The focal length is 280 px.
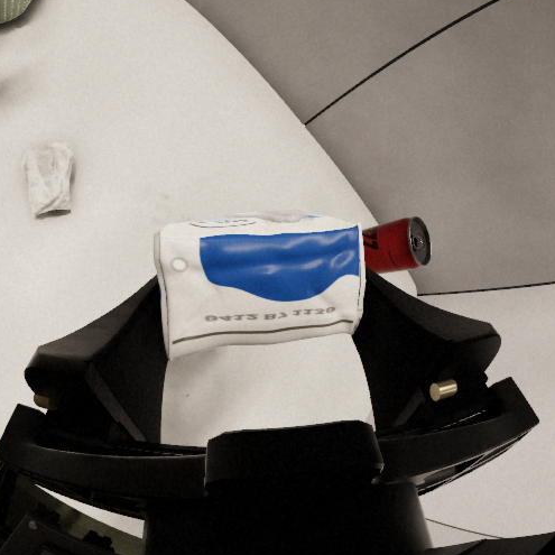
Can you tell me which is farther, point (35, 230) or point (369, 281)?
point (35, 230)

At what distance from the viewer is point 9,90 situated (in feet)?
0.50

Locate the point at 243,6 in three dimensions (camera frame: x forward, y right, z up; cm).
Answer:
(26.4, -4.3, 38.9)

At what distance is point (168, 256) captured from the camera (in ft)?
0.25

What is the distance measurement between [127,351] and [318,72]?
0.40m

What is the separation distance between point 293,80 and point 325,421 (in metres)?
0.50

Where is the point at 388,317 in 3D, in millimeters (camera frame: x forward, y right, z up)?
(81, 34, -13)

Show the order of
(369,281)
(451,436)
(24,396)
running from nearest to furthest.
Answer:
1. (451,436)
2. (369,281)
3. (24,396)

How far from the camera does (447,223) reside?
1.259 feet

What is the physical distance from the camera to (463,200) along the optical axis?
33.5 cm

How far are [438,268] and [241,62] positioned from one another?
1.627 ft

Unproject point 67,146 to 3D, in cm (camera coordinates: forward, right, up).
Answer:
(18.5, -19.3, 11.7)

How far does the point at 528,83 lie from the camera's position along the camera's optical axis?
16.0 centimetres

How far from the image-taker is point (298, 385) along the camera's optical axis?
0.34 m

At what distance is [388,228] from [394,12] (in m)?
0.25

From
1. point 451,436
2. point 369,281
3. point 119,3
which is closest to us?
point 451,436

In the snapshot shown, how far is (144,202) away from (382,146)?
32.3 centimetres

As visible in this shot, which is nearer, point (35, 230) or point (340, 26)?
point (35, 230)

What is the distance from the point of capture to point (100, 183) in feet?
0.74

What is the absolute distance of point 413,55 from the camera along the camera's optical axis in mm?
220

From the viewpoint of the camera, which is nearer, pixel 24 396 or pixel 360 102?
pixel 24 396

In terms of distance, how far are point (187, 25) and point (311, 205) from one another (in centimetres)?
35.0

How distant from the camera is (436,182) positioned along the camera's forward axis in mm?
342
